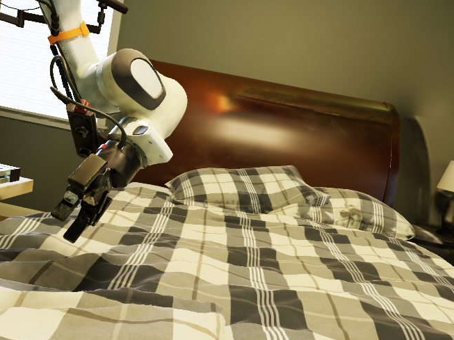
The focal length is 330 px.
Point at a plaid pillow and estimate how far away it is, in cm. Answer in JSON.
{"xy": [185, 187], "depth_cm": 158.5}
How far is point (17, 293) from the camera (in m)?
0.483
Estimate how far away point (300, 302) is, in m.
0.737
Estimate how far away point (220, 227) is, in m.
1.232
